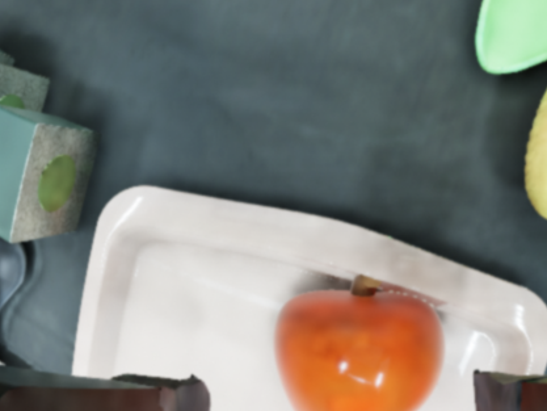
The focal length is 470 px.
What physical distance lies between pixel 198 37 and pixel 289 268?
0.08 m

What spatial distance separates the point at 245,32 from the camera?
0.476 feet

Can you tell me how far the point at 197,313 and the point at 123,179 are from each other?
0.05 meters

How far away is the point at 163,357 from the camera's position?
0.509 feet

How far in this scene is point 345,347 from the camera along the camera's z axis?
0.381 ft

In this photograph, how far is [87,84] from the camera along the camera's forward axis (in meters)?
0.16

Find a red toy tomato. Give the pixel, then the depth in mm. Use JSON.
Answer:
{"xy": [346, 340], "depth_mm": 117}

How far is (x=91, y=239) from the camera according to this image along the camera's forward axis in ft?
0.52

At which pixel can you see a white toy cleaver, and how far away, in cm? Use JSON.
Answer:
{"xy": [8, 263], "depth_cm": 15.2}

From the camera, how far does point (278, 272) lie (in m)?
0.15

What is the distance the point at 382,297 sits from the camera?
13.3cm

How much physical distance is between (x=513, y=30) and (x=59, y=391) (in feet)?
0.49

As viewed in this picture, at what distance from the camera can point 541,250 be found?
5.27 inches

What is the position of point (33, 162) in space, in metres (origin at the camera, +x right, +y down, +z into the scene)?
(-0.069, -0.010, 0.123)

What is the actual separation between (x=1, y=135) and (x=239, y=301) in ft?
0.29

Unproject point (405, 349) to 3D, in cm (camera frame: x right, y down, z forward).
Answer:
(3.3, 3.8, 11.5)
